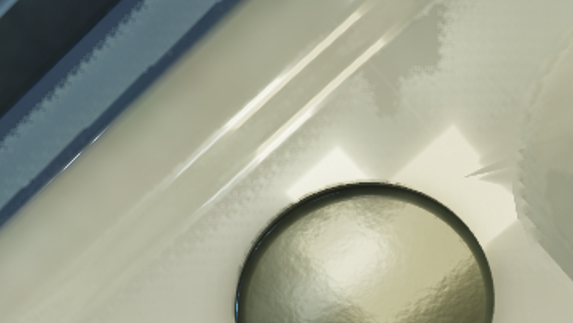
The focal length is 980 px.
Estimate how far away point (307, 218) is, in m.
0.24
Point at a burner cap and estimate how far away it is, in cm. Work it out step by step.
Pixel: (323, 295)
Opposite edges: (235, 304), (494, 304)
Size in the image = 494 - 235 = 259 px
Physical size ≈ 6.5 cm
Distance from the camera = focal length · physical size / size in the image = 980 · 6.5 / 259 = 24.6 cm
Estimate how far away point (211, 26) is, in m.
0.23
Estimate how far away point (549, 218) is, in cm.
25.4
